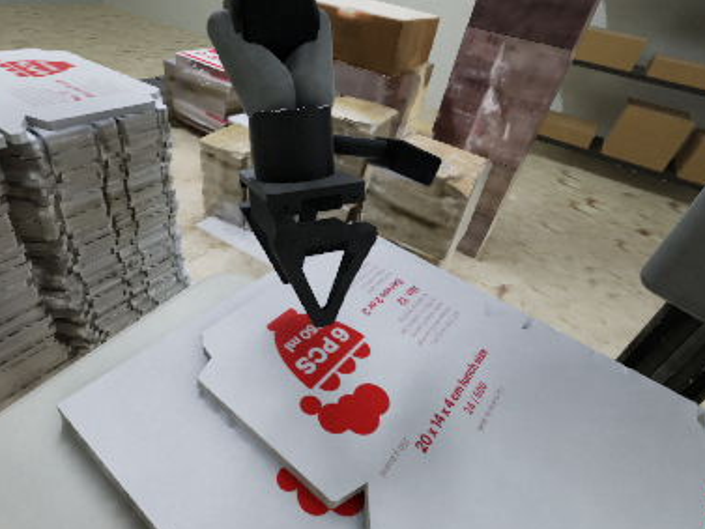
| pixel (311, 350) depth (from camera) (inches) | 14 |
| the maroon block located at (500, 92) depth (inches) | 59 |
| the batch located at (129, 120) depth (inches) | 18 |
| pixel (331, 513) depth value (inches) | 10 |
| sensor-to-pixel (432, 479) distance (inches) | 11 |
| deeper object, pixel (225, 511) vs pixel (335, 126) | pixel (335, 126) |
| depth at pixel (316, 399) (inches) | 12 |
| pixel (384, 221) range from camera (inches) | 52 |
